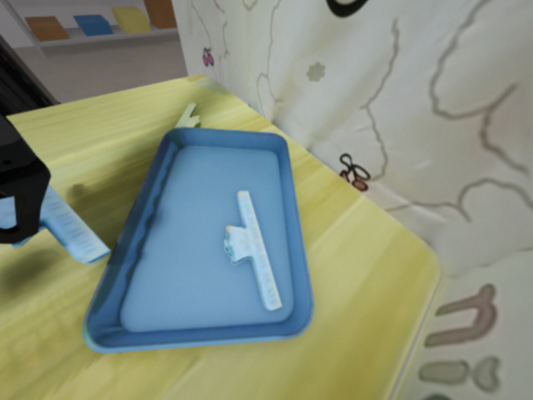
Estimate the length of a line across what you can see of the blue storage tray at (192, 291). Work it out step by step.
Actual size: about 27.8 cm
Opposite edges: (183, 126), (200, 345)
Apparent size = sqrt((200 - 183)^2 + (345 - 126)^2) = 220 px
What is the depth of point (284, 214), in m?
0.247
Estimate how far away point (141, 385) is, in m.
0.145
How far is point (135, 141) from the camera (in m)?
0.299
